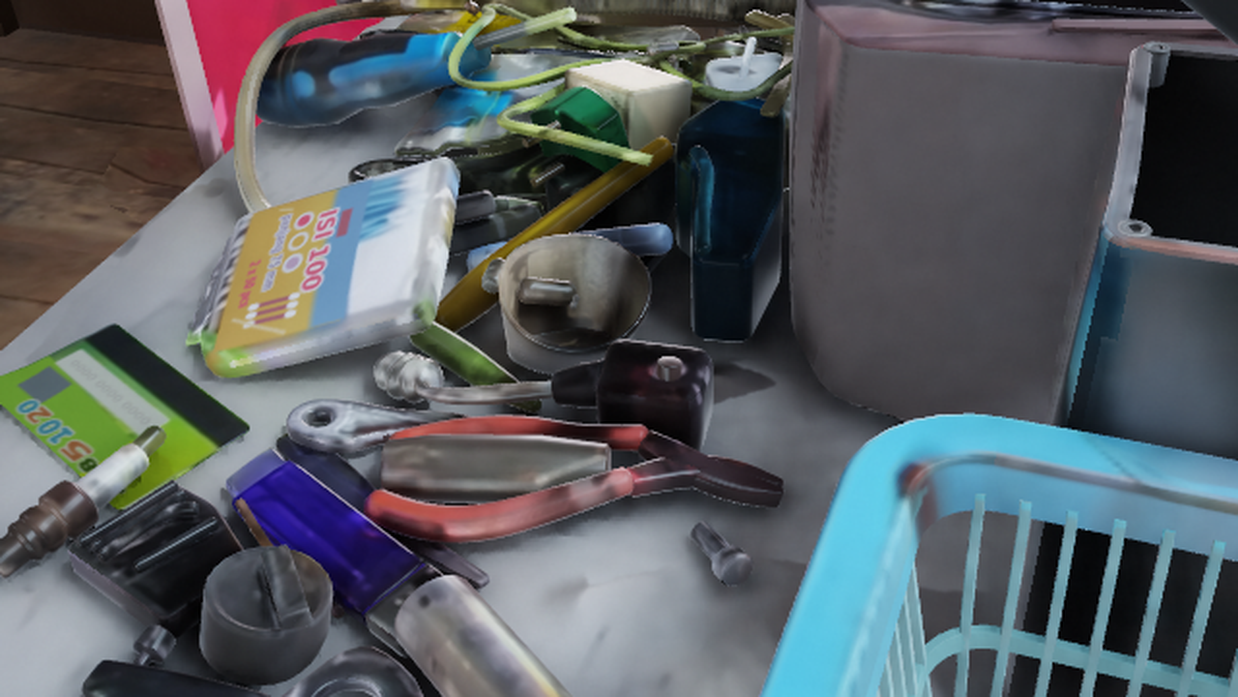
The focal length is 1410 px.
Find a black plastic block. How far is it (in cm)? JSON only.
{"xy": [165, 552], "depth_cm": 40.1}
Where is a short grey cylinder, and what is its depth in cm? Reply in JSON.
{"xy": [256, 626], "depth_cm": 36.9}
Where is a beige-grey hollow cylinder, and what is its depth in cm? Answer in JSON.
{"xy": [554, 326], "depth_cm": 49.3}
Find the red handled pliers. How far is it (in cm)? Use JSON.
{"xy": [720, 475], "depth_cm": 41.7}
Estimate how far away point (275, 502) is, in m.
0.42
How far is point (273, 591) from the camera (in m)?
0.37
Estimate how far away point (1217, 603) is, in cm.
29.7
